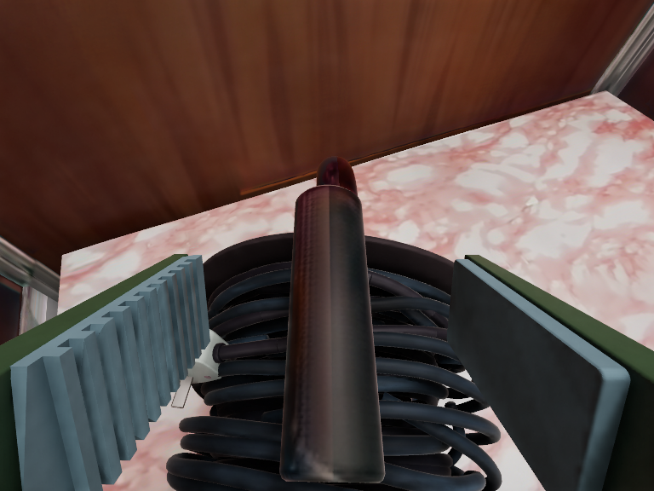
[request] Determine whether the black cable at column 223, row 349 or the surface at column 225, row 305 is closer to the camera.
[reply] the black cable at column 223, row 349
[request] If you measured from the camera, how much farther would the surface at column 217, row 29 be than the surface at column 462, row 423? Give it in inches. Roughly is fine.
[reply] roughly 9 in
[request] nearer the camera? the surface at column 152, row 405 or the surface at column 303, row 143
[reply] the surface at column 152, row 405
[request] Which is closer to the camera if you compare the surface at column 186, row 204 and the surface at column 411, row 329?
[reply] the surface at column 411, row 329
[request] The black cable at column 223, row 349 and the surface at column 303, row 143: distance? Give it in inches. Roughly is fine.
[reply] roughly 17 in
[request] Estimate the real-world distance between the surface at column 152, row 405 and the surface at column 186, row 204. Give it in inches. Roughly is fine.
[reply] roughly 21 in
